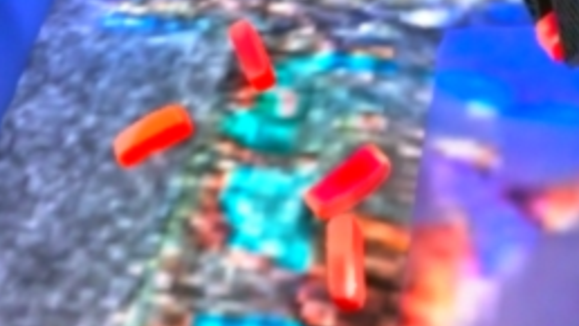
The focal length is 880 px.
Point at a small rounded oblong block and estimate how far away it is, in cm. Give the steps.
Position in the image: (353, 241)
Endpoints: (346, 213), (346, 310)
Size in pixels = 310 - 213 = 97 px
Physical size ≈ 3.4 cm
Distance = focal length * physical size / size in pixels = 880 * 3.4 / 97 = 30.8 cm
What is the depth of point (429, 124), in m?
0.344
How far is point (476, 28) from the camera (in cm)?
36.0
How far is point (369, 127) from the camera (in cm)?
34.5
